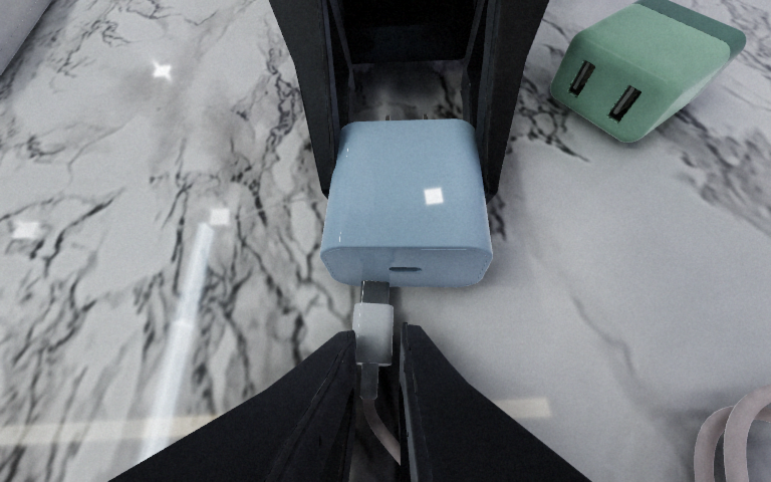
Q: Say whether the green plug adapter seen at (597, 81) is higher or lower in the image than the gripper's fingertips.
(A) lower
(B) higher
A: B
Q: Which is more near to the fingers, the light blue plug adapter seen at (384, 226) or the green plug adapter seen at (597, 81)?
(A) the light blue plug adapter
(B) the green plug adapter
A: A
